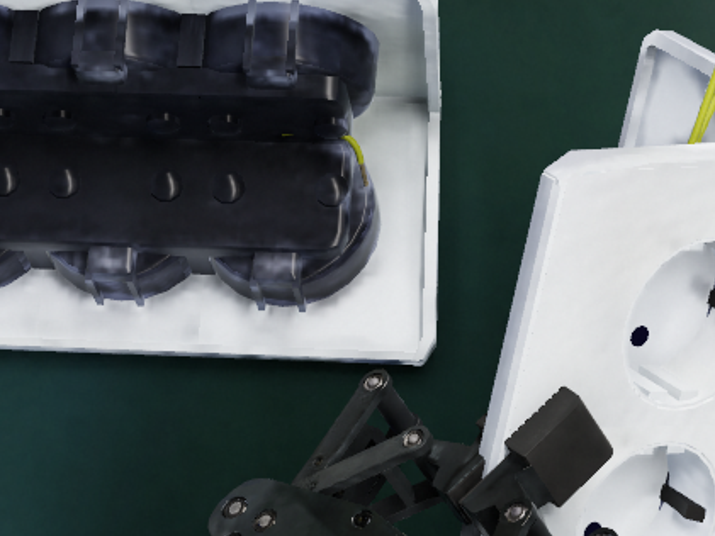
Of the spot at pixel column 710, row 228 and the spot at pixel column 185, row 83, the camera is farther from the spot at pixel column 185, row 83.
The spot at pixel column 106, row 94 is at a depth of 813 mm.
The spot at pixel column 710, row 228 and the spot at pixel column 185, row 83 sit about 227 mm from each other.
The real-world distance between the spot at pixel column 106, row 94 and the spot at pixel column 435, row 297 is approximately 112 mm.
